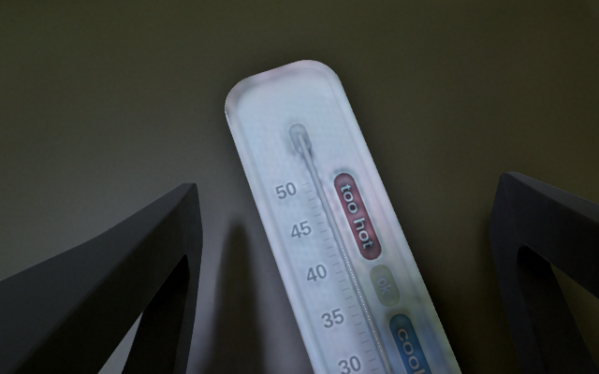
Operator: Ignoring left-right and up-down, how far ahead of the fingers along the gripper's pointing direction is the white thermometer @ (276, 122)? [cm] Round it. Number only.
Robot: 3
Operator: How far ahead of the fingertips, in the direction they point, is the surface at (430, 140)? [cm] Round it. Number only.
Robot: 4
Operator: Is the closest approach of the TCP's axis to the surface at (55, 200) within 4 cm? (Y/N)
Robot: N
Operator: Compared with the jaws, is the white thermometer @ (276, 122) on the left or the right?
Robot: left
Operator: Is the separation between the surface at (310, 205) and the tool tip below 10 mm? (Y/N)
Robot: N
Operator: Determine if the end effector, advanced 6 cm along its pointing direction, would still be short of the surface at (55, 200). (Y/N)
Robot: N
